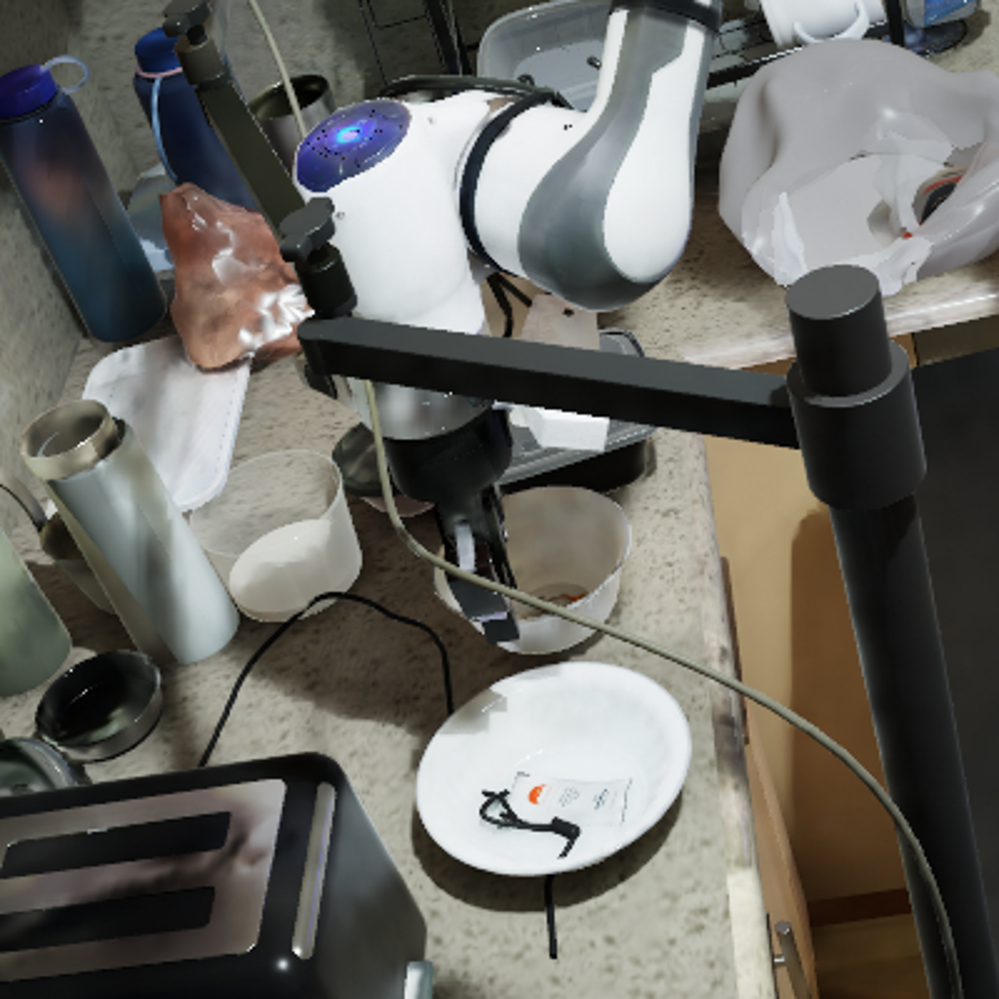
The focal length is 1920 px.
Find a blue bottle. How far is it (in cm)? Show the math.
Location: (93, 268)
Edges: (30, 219), (117, 190)
Apparent size = √((117 − 30)² + (219 − 190)²) = 92 px
True size ≈ 8.7 cm
Depth = focal length × true size / apparent size = 1920 × 8.7 / 92 = 181.6 cm
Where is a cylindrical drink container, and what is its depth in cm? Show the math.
Location: (176, 618)
Edges: (55, 406), (207, 659)
Apparent size = √((207 − 55)² + (659 − 406)²) = 295 px
True size ≈ 23.0 cm
Depth = focal length × true size / apparent size = 1920 × 23.0 / 295 = 149.7 cm
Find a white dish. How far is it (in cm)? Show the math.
Location: (563, 705)
Edges: (429, 831), (678, 707)
Apparent size = √((678 − 429)² + (831 − 707)²) = 278 px
True size ≈ 17.9 cm
Depth = focal length × true size / apparent size = 1920 × 17.9 / 278 = 123.6 cm
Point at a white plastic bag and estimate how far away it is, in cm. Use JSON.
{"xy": [807, 153], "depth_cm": 161.8}
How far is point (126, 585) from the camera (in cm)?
143.9
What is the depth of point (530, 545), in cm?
142.9
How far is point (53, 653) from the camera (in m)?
1.53
